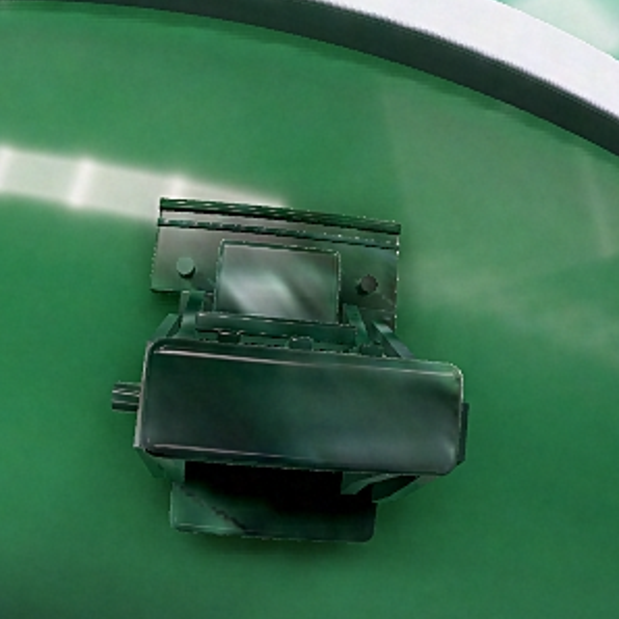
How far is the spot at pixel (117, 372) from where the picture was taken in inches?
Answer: 4.5 in.
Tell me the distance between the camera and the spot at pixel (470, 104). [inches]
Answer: 5.5 in.
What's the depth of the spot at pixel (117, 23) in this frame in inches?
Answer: 5.1 in.
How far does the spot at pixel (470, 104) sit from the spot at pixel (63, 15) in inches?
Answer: 4.7 in.
